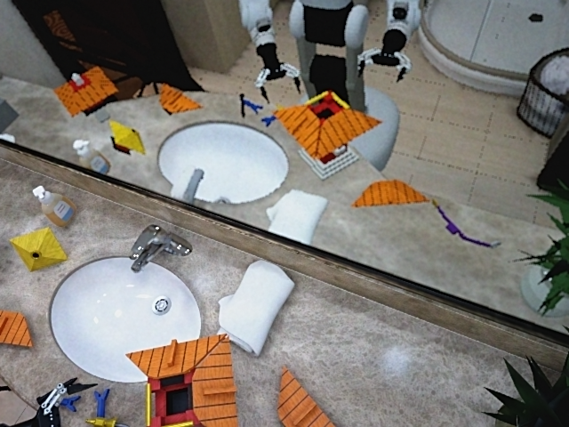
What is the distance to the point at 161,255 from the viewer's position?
4.009 feet

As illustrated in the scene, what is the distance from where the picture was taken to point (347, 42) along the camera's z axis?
0.458 metres

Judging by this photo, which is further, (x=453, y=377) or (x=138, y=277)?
(x=138, y=277)

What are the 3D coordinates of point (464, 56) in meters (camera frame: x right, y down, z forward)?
(0.179, -0.156, 0.414)

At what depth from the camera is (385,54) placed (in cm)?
45.1

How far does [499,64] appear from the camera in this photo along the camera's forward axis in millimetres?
406

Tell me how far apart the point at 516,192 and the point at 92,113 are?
78.6 cm

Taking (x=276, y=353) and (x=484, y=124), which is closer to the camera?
(x=484, y=124)

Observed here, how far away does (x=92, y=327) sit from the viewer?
4.133ft

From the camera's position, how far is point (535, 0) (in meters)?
0.347

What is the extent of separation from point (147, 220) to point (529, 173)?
42.18 inches

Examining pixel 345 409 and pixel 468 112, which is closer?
pixel 468 112

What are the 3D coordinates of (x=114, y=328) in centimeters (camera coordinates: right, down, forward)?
(-52.0, 35.2, 127.6)

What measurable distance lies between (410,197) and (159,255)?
81.8 cm

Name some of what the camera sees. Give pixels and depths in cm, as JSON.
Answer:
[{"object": "green leafy plant", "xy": [548, 400], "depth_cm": 72.0}, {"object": "yellow pyramid", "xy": [44, 252], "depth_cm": 120.2}, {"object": "white towel", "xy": [245, 313], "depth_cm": 105.1}, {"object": "temple", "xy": [203, 389], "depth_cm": 80.8}, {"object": "orange plank-lined panel", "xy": [301, 408], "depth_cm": 94.2}]

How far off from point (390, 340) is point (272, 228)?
40.5cm

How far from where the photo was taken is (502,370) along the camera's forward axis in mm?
961

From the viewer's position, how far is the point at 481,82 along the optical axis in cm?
43.0
